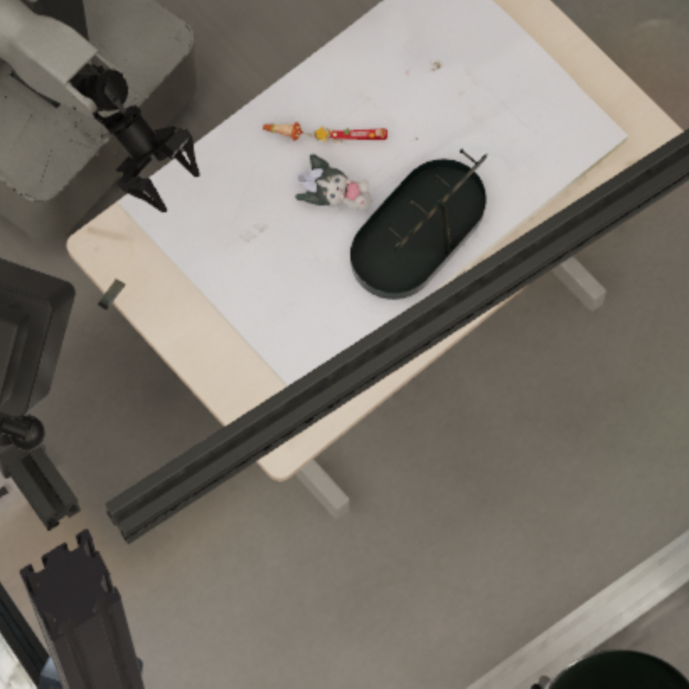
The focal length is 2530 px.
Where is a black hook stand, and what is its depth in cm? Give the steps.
Location: (433, 199)
Edges: (364, 289), (485, 153)
Apparent size = √((485 − 364)² + (289 − 153)²) = 182 px
Real size ≈ 32.4 cm
Distance = focal length × real size / apparent size = 2530 × 32.4 / 182 = 450.4 cm
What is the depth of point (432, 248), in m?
4.492
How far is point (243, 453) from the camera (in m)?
2.620
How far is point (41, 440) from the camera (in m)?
2.498
